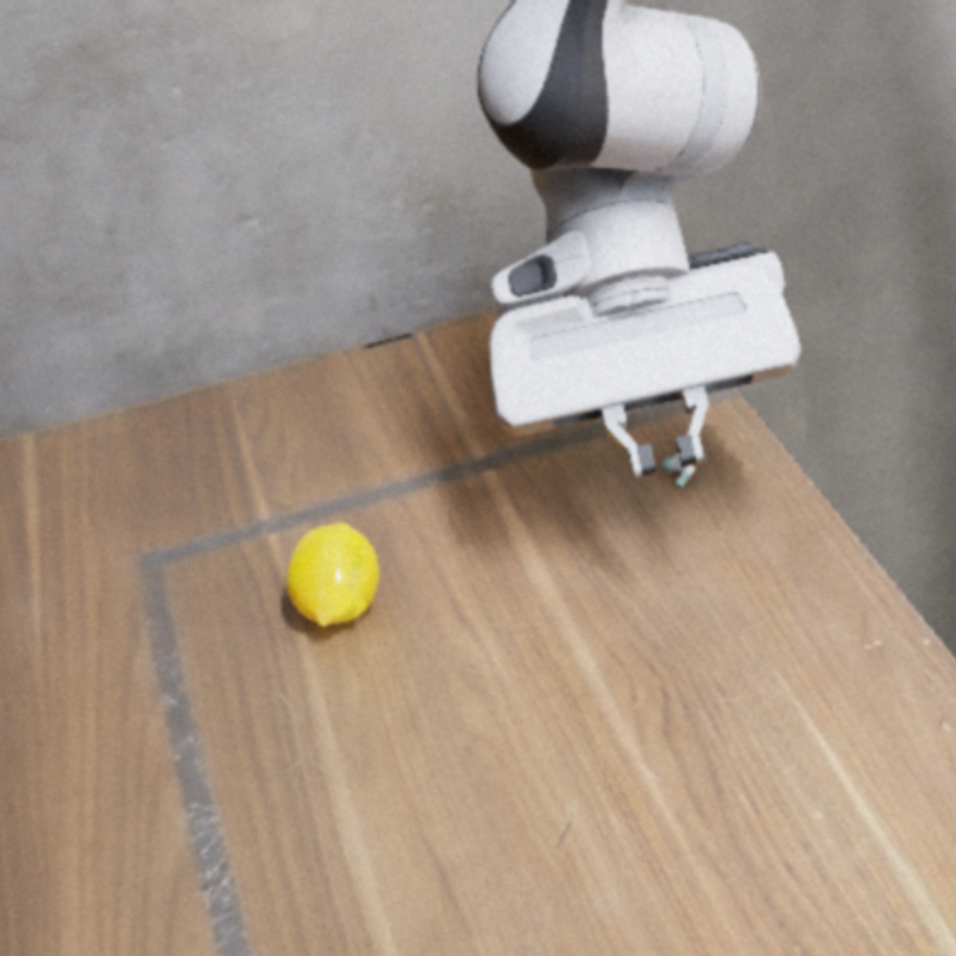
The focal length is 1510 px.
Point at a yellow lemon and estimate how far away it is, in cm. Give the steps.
Pixel: (350, 581)
Edges: (310, 530), (353, 617)
Span in pixels = √((353 − 310)² + (617 − 530)²) = 97 px
Physical span ≈ 6.8 cm
Distance = focal length × physical span / span in pixels = 1510 × 6.8 / 97 = 105.9 cm
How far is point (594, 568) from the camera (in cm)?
107.4
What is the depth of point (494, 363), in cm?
96.5
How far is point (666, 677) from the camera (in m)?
0.981
